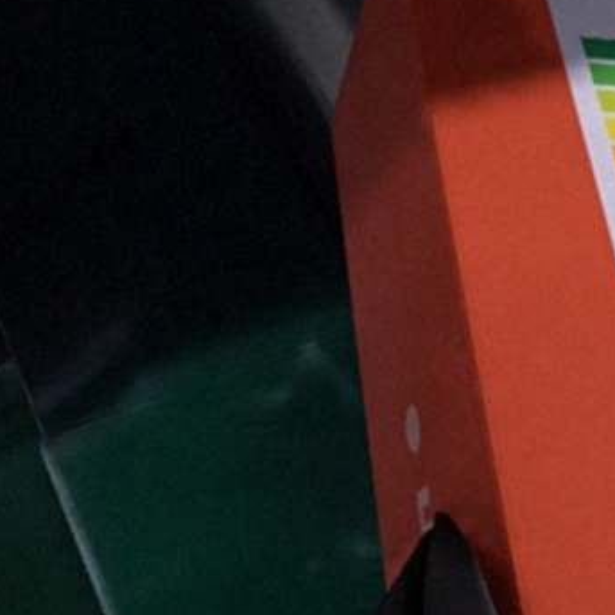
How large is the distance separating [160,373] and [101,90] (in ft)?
0.378

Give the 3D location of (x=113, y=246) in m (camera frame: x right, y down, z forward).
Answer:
(-0.063, -0.021, 0.293)

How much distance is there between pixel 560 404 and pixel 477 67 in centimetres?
5.0

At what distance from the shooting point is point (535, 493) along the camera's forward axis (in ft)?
0.292

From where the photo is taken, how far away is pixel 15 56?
32.1 cm

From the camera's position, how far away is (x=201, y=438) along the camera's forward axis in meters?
0.270

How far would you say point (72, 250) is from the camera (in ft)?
0.949

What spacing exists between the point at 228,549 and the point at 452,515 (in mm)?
163

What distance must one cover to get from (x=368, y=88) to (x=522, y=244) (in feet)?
0.171

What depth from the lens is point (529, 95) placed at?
0.371 feet

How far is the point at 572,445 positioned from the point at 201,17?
30.2cm

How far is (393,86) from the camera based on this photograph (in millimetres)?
126

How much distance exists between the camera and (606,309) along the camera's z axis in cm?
10.0

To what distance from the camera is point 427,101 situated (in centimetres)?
11.1

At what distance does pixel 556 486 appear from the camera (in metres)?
0.090

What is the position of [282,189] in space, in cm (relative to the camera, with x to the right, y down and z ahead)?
(-0.8, -4.5, 32.0)

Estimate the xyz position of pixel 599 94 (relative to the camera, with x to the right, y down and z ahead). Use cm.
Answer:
(4.2, -3.1, 11.5)
